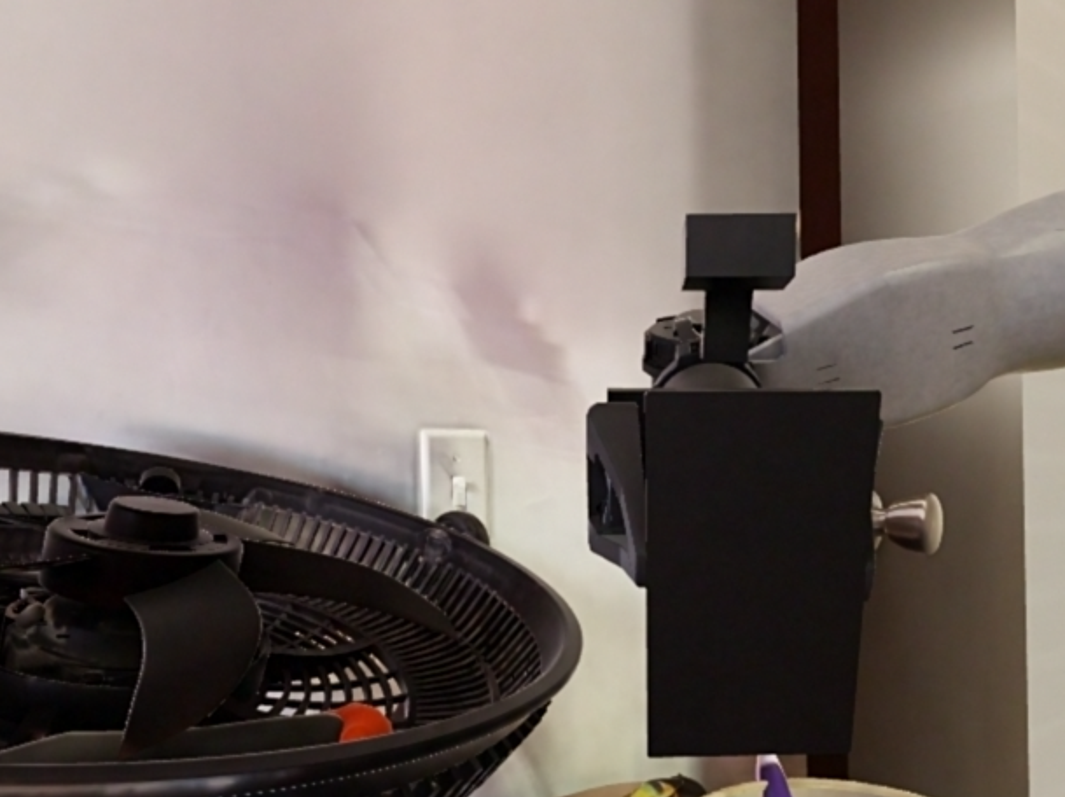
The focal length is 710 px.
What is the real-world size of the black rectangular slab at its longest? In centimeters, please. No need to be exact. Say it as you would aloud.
twelve centimetres

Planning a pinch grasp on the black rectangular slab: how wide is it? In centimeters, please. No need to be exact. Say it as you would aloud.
seven centimetres

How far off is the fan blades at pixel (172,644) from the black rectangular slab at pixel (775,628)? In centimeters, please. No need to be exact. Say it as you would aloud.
twenty-four centimetres

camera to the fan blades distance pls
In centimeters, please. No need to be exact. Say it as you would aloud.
twenty-nine centimetres

